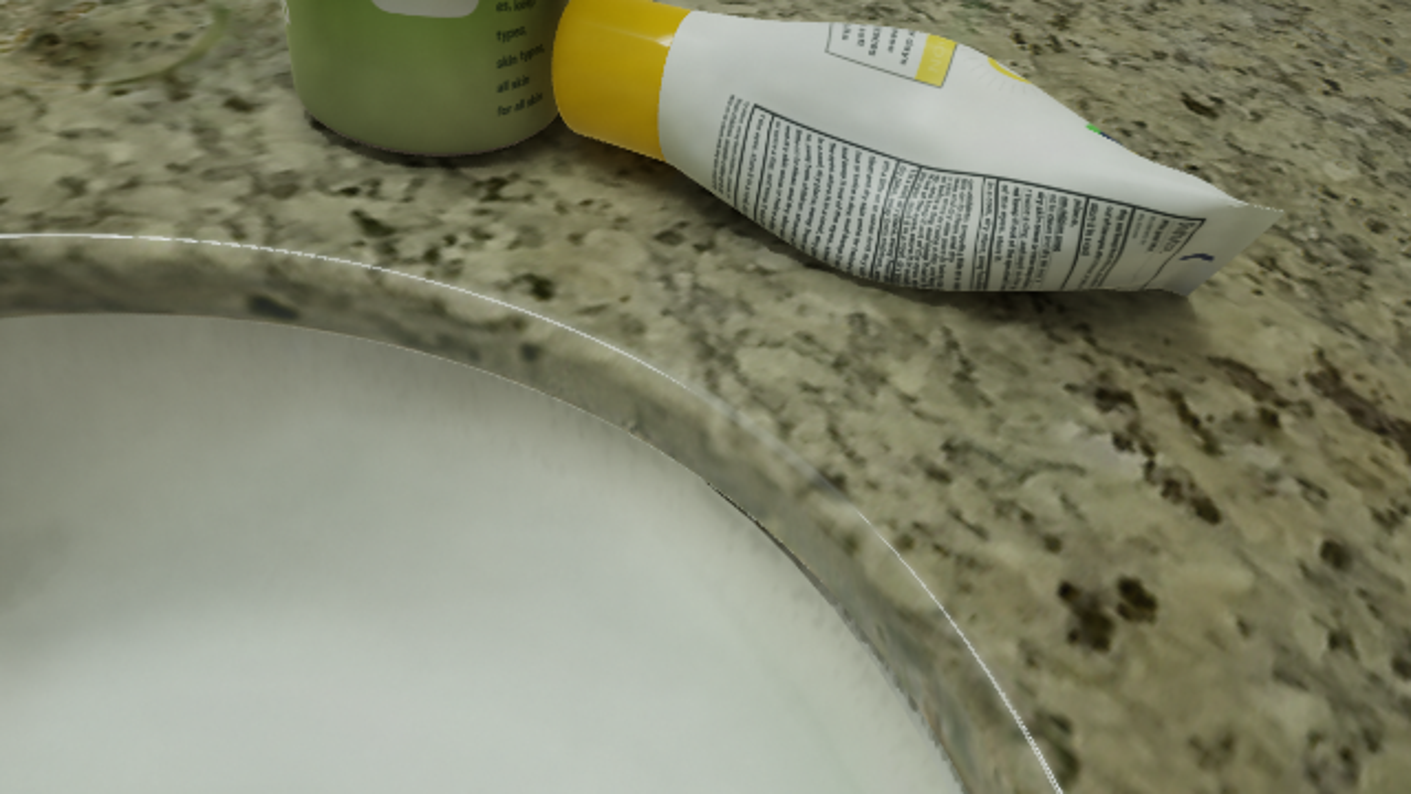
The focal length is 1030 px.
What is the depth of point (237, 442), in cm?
26.0
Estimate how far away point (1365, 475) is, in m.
0.215
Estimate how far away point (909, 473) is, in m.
0.197
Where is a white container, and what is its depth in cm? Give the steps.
Pixel: (819, 115)
Endpoints: (672, 42), (1173, 293)
Size in the image = √((1173 − 672)² + (293 − 42)²) = 560 px
True size ≈ 13.1 cm
Depth = focal length × true size ÷ size in the image = 1030 × 13.1 ÷ 560 = 24.1 cm
